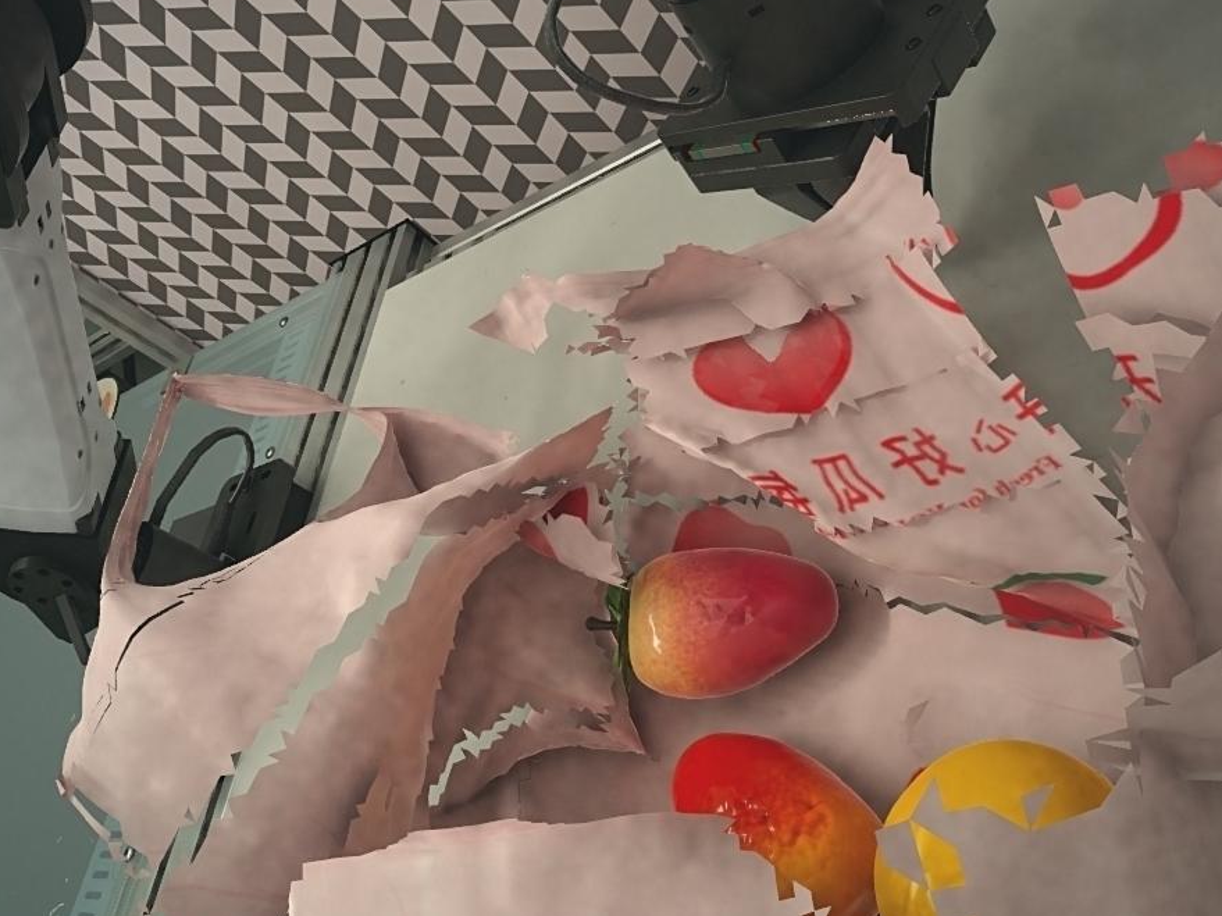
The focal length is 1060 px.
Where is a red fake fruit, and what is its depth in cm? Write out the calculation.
Position in the image: (683, 605)
Endpoints: (615, 636), (838, 604)
Apparent size = √((838 - 615)² + (636 - 604)²) = 225 px
Physical size ≈ 7.7 cm
Depth = focal length · physical size / apparent size = 1060 · 7.7 / 225 = 36.3 cm
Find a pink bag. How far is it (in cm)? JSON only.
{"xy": [1218, 870], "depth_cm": 13.5}
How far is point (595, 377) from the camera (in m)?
0.529
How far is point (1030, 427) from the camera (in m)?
0.297
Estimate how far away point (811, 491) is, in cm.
30.5
